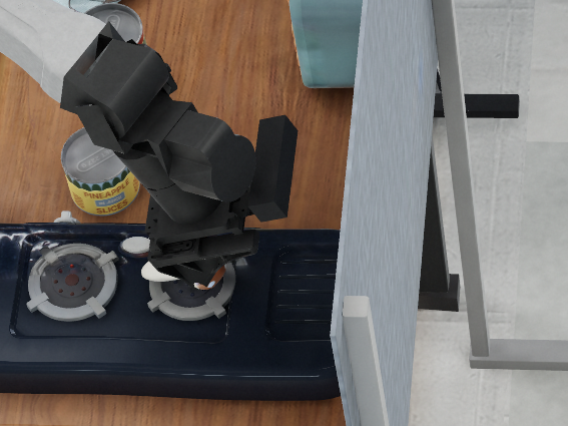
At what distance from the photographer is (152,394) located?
302.0 centimetres

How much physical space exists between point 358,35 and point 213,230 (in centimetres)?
29.9

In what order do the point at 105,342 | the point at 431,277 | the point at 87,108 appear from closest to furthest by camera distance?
the point at 87,108, the point at 105,342, the point at 431,277

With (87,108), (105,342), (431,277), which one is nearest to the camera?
(87,108)

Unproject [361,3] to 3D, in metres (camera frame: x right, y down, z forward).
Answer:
(0.071, -0.191, 3.068)

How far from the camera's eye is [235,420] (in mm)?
3002

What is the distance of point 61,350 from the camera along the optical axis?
300.9cm

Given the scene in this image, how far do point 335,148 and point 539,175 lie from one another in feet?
2.693

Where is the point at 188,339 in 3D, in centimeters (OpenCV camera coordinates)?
(-8.5, 11.3, 300.6)

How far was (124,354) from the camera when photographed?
3.000 m

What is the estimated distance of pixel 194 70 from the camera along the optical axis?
3.225 m

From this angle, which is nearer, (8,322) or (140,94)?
(140,94)

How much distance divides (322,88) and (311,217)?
0.147 metres

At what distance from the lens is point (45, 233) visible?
3083mm

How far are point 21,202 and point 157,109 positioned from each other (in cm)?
37.5

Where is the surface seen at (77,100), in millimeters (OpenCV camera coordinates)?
(-172, -94, 2801)

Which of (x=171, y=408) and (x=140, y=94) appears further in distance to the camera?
(x=171, y=408)

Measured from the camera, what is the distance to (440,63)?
3.326 metres

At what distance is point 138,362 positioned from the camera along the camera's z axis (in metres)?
2.994

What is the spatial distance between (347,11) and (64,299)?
369 millimetres

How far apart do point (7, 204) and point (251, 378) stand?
1.091 ft

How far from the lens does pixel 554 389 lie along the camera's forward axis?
148.56 inches

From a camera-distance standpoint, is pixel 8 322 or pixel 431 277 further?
pixel 431 277
